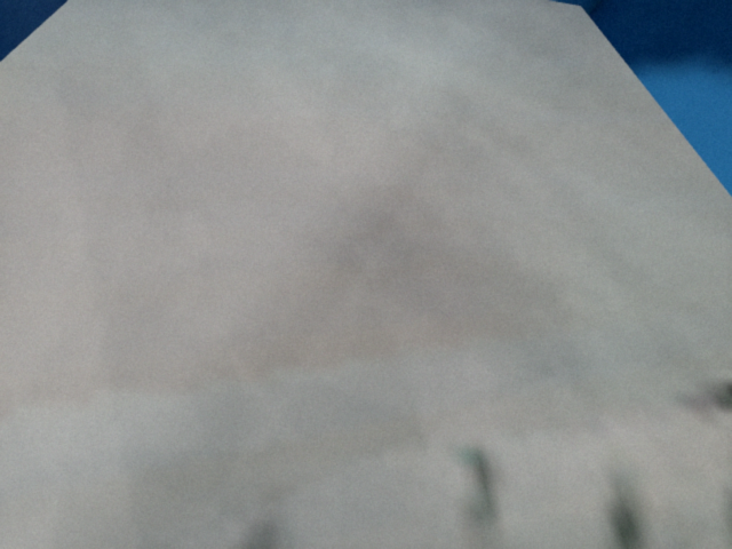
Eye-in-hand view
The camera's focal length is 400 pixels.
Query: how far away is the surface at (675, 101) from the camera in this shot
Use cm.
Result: 26.8 centimeters.
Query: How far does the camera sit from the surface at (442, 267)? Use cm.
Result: 3.3 centimeters.
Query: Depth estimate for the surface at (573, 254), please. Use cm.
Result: 3.6 centimeters.
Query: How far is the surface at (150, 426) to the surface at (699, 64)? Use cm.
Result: 35.3 centimeters.
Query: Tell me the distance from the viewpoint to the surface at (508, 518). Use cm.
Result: 2.3 centimeters.
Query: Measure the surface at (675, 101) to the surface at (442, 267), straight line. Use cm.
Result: 33.1 centimeters.
